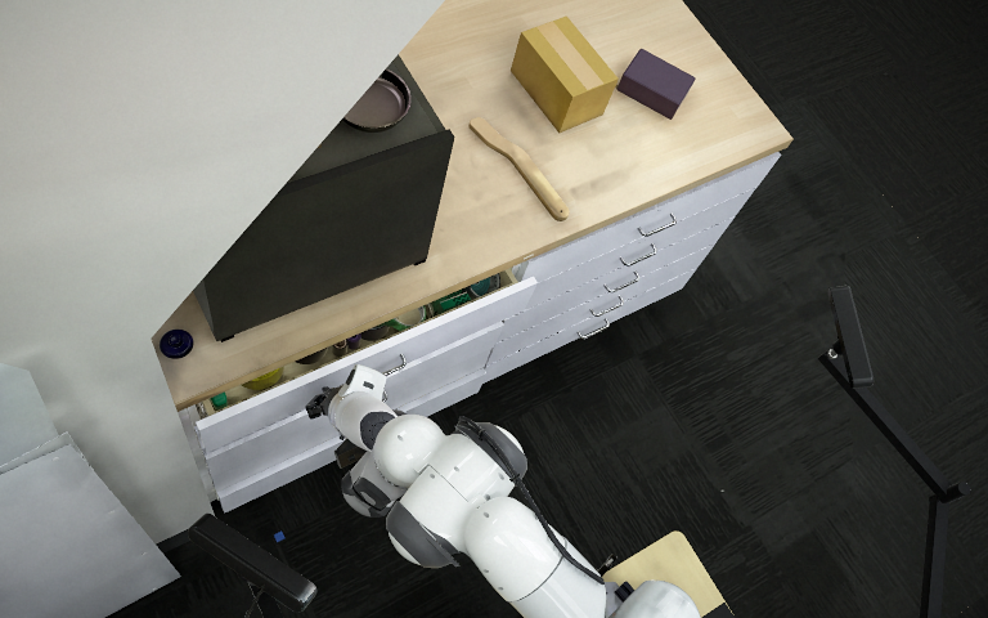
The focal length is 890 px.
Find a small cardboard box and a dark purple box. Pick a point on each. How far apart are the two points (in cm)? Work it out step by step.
Small cardboard box: pixel (564, 68), depth ~ 202.4 cm
Dark purple box: pixel (668, 80), depth ~ 216.3 cm
Gap across the image ~ 26.3 cm
Depth gap = 216.3 - 202.4 = 13.9 cm
Straight-line distance = sqrt(gap across the image**2 + depth gap**2) = sqrt(26.3**2 + 13.9**2) = 29.7 cm
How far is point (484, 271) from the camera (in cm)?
189.3
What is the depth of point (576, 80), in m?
2.015
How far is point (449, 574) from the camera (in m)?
2.457
